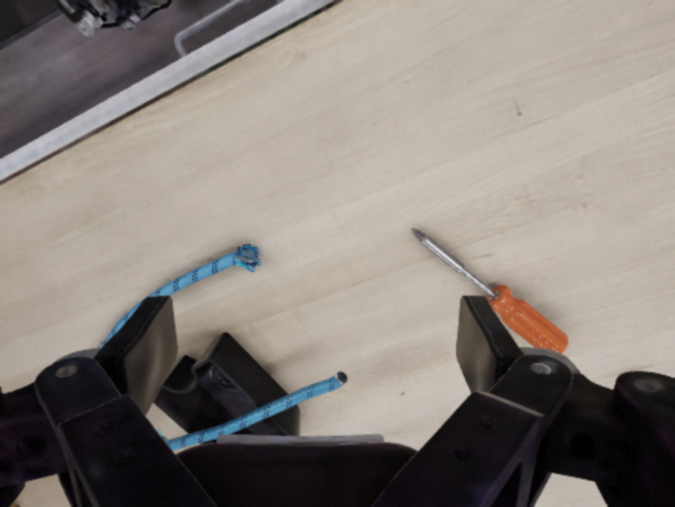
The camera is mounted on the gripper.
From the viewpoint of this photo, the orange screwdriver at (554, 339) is 46.1 centimeters away.
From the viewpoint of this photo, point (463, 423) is 8.0 centimeters away.
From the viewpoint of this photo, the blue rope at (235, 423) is 49.4 centimeters away.
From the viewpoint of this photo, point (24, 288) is 52.5 centimeters away.
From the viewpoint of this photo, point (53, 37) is 121.9 centimeters away.
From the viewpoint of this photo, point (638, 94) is 38.3 centimeters away.
